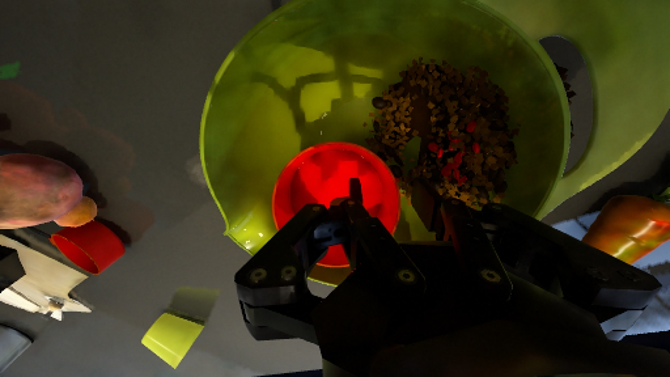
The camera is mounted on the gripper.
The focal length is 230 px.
depth separation the red measuring cup at (87, 238) to the yellow-green cup at (182, 333) (cm) ... 15.7
farther target (the surface at (660, 197), the surface at (599, 15)) ... surface at (660, 197)
range to the surface at (395, 212) (cm) ... 16.1
the surface at (230, 140) z-depth (cm) ... 14.9
